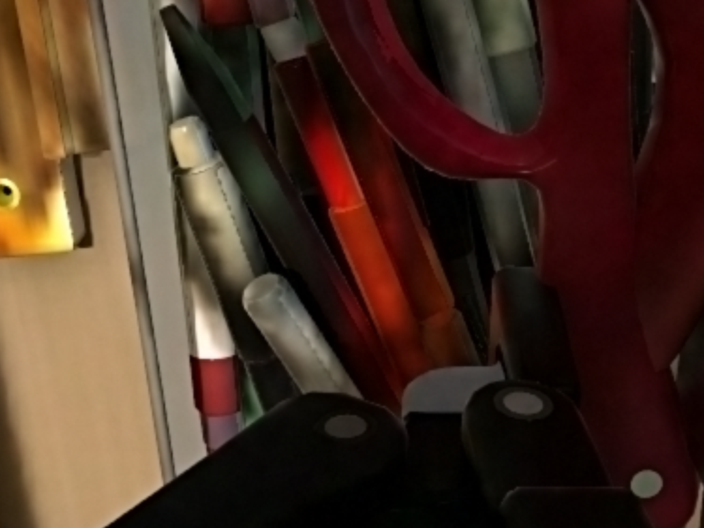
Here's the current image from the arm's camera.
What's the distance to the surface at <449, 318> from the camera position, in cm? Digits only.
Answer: 23.3
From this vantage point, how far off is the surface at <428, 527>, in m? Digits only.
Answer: 0.121
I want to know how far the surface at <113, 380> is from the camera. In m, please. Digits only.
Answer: 0.288
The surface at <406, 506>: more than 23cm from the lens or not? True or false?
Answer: false
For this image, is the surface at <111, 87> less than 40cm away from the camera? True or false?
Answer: true
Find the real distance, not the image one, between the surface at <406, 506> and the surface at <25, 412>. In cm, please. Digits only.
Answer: 19.1
